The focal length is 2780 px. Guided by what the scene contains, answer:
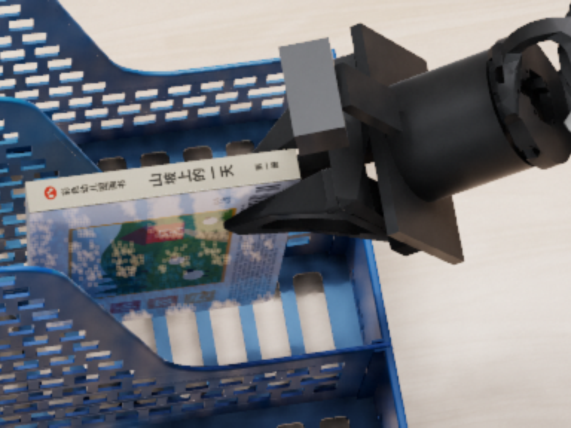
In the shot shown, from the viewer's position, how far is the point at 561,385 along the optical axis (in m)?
1.52

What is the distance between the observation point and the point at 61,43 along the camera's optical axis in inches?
55.22

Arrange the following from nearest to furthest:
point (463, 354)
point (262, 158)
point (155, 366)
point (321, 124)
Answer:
point (321, 124) → point (262, 158) → point (155, 366) → point (463, 354)

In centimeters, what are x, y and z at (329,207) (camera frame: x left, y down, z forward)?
(-2.0, -0.3, 125.1)

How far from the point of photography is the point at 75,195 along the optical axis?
1.26m

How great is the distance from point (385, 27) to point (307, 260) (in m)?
0.15

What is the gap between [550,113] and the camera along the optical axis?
125.5 centimetres

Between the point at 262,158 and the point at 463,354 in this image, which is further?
the point at 463,354

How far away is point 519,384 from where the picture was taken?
1514 millimetres

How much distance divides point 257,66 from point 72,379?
20.4cm

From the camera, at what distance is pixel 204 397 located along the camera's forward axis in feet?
4.76

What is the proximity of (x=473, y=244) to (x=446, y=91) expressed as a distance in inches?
12.33

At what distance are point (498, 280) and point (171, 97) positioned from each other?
209mm

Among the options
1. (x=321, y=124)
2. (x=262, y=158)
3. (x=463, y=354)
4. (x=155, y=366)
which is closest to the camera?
(x=321, y=124)

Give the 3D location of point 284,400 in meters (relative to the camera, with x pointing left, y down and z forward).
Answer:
(0.000, 0.099, 1.482)

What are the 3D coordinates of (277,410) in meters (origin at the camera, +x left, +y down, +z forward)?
(0.004, 0.106, 1.491)

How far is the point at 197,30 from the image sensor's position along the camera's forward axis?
157.2 cm

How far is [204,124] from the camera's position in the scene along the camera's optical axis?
1539 millimetres

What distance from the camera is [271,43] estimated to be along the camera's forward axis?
5.162 feet

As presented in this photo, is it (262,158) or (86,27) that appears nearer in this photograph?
(262,158)

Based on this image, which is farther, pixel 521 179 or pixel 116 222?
pixel 521 179

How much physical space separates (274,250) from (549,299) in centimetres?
23.1

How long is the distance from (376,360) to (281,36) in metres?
0.23
